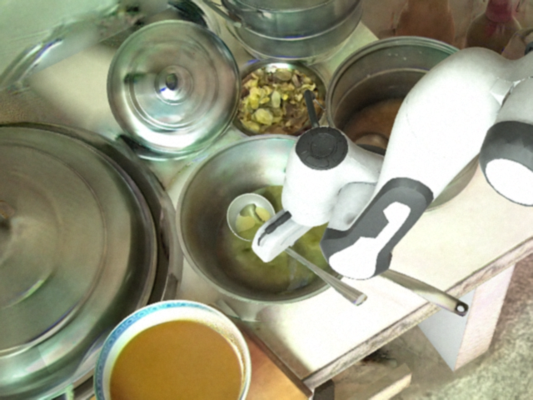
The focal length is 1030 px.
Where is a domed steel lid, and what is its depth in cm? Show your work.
Location: (191, 92)
Edge pixels: (106, 87), (241, 87)
Size in pixels = 241 - 106 = 135 px
Real size ≈ 25.2 cm
Distance = focal length × real size / size in pixels = 1030 × 25.2 / 135 = 192.3 cm
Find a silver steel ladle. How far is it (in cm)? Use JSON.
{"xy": [264, 211], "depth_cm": 186.1}
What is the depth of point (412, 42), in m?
1.88
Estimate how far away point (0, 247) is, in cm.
175.5
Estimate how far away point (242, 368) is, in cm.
164.7
